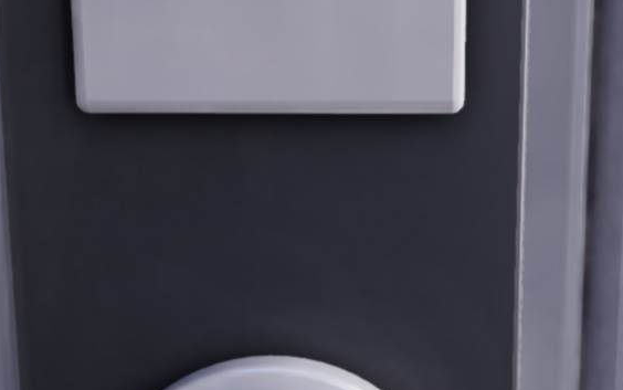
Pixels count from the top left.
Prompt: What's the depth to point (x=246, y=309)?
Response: 14.4 centimeters

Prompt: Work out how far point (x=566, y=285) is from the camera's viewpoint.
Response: 14.4 centimeters

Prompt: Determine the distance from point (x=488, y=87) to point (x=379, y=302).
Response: 3.3 centimeters

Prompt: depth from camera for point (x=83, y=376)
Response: 14.6 centimeters

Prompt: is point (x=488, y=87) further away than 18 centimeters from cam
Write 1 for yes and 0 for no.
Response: 0

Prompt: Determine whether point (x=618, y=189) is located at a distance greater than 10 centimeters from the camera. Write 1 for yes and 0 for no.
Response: 1

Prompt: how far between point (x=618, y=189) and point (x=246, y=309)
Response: 5.4 centimeters

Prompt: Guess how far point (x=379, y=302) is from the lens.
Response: 14.3 centimeters

